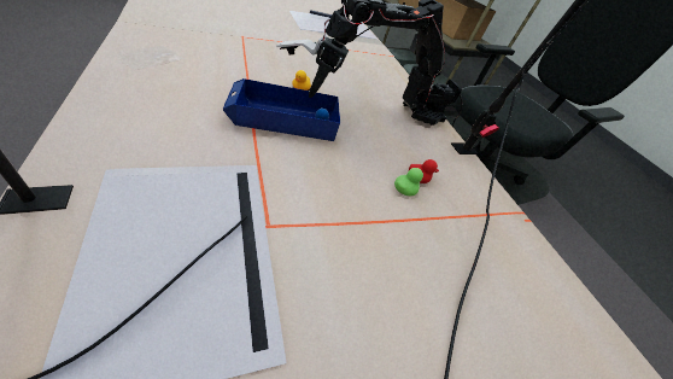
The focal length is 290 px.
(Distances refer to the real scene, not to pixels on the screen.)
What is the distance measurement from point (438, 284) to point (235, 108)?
0.44m

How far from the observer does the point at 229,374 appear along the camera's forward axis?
28.4cm

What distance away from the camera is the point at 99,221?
1.167ft

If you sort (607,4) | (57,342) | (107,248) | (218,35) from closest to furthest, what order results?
(57,342)
(107,248)
(218,35)
(607,4)

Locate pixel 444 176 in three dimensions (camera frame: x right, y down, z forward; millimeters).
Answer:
(216, -26, 591)

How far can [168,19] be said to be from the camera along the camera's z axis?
793 mm

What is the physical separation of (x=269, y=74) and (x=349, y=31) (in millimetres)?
295

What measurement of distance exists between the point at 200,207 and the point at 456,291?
14.82 inches

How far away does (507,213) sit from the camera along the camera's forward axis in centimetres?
55.8

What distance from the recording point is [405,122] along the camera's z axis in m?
0.71

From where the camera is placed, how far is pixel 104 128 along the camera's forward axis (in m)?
0.47

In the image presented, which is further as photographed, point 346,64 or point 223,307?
point 346,64

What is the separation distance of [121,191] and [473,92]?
5.732ft

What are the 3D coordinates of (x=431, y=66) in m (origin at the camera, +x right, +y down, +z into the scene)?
(0.196, -0.256, 0.611)

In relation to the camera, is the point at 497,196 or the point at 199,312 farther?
the point at 497,196

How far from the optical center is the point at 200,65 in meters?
0.67

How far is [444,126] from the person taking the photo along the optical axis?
73.8 centimetres
